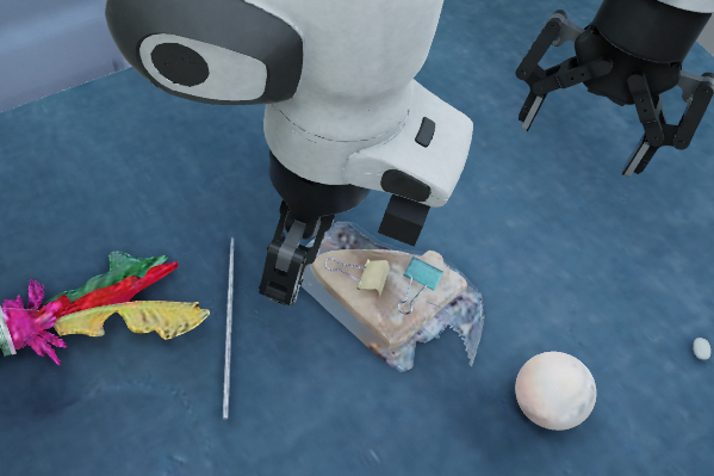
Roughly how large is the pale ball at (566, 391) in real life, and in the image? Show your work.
Real size ≈ 6.3 cm
Opposite edges: (514, 391), (595, 391)
Size in the image = 595 - 514 = 81 px
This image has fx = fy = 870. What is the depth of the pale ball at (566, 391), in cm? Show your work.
Distance from the camera = focal length * real size / size in the image = 870 * 6.3 / 81 = 67.7 cm
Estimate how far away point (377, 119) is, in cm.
50.1
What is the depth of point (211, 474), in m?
0.70
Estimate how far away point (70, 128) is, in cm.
88.3
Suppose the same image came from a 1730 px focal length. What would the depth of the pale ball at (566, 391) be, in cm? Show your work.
Distance from the camera = focal length * real size / size in the image = 1730 * 6.3 / 81 = 134.6 cm
